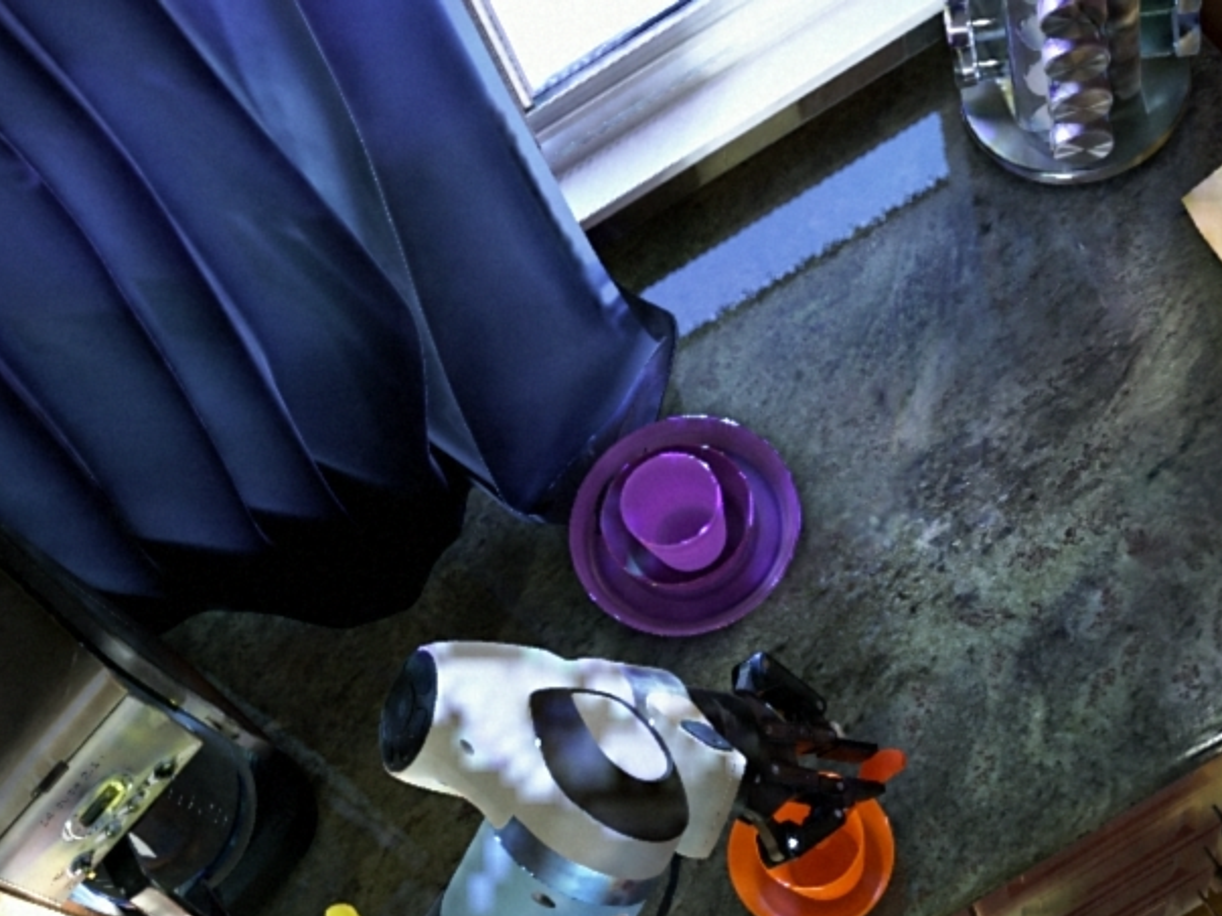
* **the purple cup at pixel (667, 525)_width:** 0.10 meters
* **the purple cup at pixel (667, 525) distance to camera:** 1.64 meters
